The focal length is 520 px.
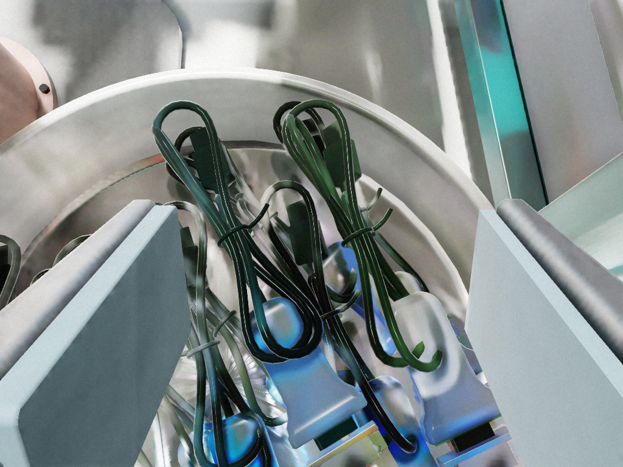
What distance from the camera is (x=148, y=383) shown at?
6.3 cm

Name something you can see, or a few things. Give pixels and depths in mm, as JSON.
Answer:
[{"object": "adapter", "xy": [424, 328], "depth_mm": 207}]

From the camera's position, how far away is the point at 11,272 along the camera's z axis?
241mm

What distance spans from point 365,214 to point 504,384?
0.180 m

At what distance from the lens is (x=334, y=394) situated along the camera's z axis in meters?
0.201

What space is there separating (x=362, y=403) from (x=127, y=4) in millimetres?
604

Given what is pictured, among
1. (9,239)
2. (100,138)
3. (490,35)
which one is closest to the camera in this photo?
(9,239)

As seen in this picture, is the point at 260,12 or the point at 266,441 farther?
the point at 260,12

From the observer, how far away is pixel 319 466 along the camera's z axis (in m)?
0.205

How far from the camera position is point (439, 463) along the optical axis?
203 millimetres

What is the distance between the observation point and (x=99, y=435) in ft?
0.162

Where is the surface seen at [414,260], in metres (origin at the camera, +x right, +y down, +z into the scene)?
(0.053, 0.014, 0.270)

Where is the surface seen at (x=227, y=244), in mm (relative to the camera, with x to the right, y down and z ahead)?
(-35, 5, 219)

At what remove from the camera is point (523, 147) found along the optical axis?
387 mm

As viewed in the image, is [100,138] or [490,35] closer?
[100,138]

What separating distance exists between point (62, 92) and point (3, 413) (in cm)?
65.2

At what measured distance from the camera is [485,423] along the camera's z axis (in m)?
0.199

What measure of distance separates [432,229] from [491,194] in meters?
0.326
